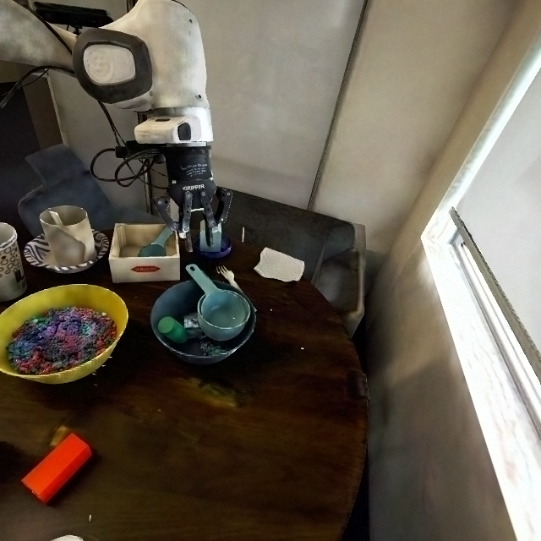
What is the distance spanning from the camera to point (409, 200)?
1725 mm

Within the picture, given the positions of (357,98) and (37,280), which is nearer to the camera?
(37,280)

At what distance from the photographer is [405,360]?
1244mm

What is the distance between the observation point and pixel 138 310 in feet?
1.878

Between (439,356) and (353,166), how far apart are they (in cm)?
111.0

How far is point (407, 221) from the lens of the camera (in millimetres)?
1753

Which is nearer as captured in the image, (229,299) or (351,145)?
(229,299)

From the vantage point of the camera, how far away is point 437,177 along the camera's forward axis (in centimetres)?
148.1

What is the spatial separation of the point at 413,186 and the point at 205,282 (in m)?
1.531

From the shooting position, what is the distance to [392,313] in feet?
5.078

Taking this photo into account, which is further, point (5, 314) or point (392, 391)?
point (392, 391)

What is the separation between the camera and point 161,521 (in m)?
0.344

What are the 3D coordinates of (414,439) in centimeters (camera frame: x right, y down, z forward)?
(47.9, 56.3, 100.3)

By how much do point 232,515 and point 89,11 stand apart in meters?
1.108

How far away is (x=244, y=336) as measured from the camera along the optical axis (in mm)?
518

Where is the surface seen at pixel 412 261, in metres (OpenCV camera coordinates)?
(0.699, -0.044, 1.490)

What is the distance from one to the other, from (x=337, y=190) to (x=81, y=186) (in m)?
1.477

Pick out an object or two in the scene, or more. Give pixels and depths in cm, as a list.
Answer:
- teal measuring cup (231, 332): 49.8 cm
- yellow bowl (29, 308): 47.3 cm
- red block (59, 470): 34.1 cm
- gravel (62, 327): 48.7 cm
